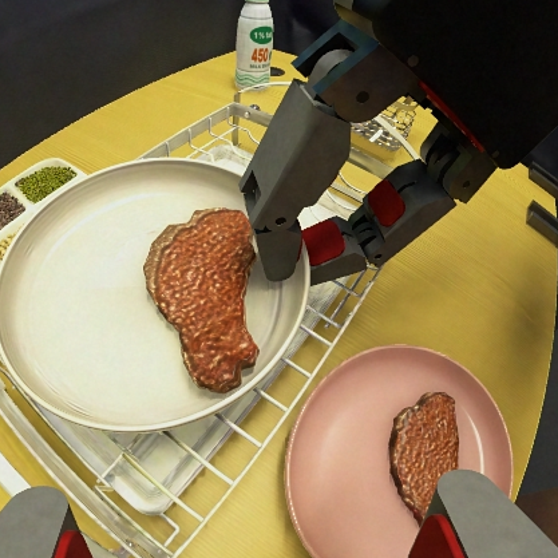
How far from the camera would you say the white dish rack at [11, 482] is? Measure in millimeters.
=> 132
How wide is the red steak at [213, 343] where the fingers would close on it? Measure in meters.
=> 0.058
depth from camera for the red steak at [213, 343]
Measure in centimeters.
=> 20.2
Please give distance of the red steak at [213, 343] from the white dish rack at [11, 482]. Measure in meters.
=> 0.131
